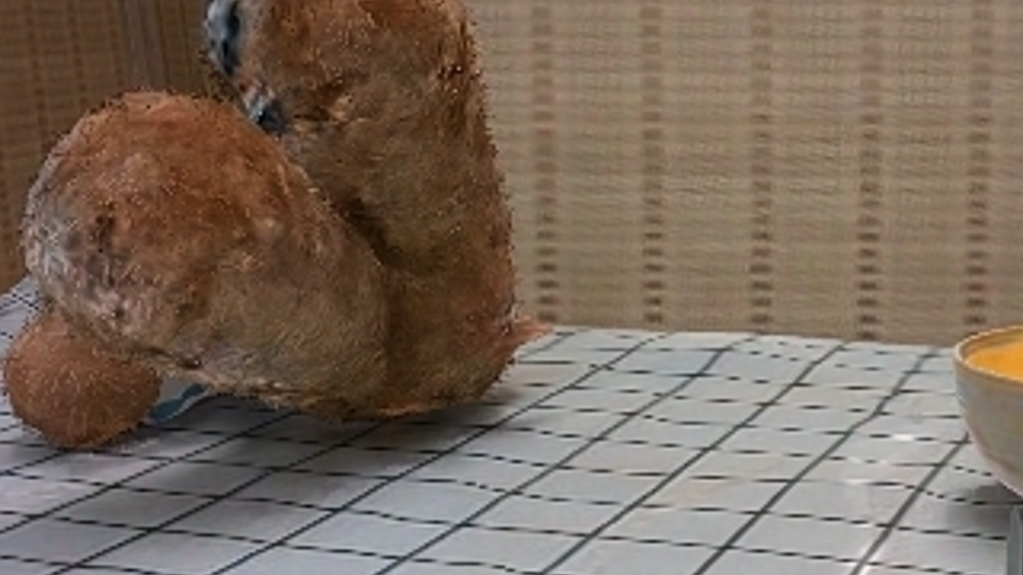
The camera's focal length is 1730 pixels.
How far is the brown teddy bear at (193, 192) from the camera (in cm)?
61.8
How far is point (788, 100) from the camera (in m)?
1.012
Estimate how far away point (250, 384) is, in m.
0.616
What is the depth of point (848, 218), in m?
1.024
